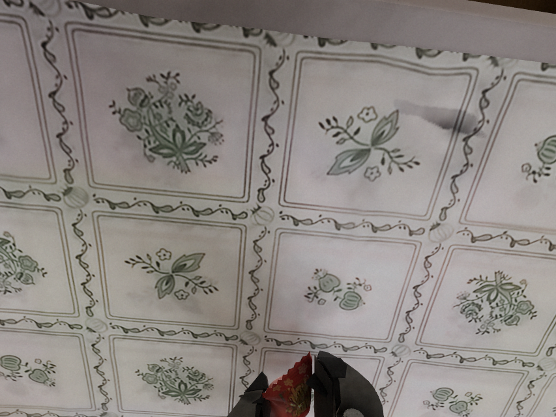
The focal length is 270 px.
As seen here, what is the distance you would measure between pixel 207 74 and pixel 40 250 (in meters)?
0.139

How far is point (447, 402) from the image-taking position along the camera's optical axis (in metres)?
0.201

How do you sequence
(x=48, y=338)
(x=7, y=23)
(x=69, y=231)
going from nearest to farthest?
(x=7, y=23) < (x=69, y=231) < (x=48, y=338)

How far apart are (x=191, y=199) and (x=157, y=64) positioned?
66 mm

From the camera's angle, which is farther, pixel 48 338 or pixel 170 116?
pixel 48 338

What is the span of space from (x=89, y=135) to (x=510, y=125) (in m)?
0.207

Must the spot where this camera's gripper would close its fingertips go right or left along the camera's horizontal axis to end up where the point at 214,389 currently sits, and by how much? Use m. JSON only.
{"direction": "left", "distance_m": 0.052}

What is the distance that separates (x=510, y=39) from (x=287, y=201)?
0.428ft

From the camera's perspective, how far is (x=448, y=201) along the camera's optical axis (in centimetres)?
14.9

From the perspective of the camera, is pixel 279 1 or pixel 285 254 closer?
pixel 279 1

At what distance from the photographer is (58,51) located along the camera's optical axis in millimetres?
120

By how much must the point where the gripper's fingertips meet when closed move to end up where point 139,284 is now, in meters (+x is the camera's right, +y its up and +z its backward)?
(-0.090, 0.060, -0.005)

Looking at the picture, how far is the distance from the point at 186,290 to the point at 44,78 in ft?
0.425

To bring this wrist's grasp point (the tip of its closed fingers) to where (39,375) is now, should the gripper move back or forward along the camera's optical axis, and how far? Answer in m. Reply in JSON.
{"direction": "forward", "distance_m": 0.028}

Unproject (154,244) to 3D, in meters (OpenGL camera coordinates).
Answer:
(-0.071, -0.021, -0.155)

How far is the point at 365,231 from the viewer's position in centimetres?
15.4

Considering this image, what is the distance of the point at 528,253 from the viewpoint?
160mm

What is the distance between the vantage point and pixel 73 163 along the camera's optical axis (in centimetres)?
13.8

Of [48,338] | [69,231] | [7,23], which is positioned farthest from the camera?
[48,338]

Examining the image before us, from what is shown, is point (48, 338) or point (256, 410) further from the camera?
point (48, 338)

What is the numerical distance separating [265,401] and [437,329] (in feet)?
0.391

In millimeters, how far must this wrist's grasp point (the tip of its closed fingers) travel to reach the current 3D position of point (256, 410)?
38

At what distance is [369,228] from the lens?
153 mm

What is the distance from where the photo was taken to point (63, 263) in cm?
15.7

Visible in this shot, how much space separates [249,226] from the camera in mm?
152

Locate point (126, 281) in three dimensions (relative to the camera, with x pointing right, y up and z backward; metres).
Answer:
(-0.092, -0.044, -0.163)

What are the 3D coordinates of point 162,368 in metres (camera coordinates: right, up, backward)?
(-0.080, -0.111, -0.188)
